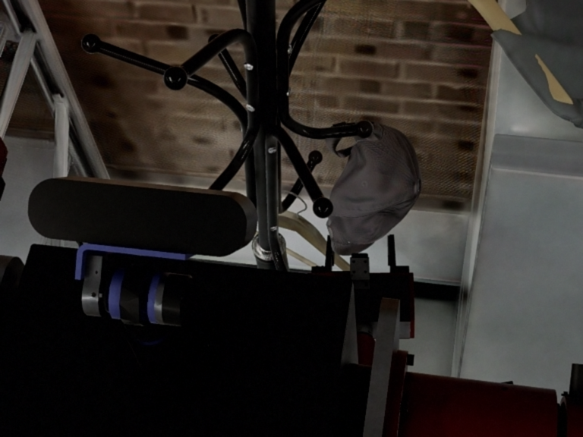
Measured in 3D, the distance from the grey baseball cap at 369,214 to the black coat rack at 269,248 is one foot.
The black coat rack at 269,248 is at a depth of six feet.
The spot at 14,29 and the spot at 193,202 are four feet apart.
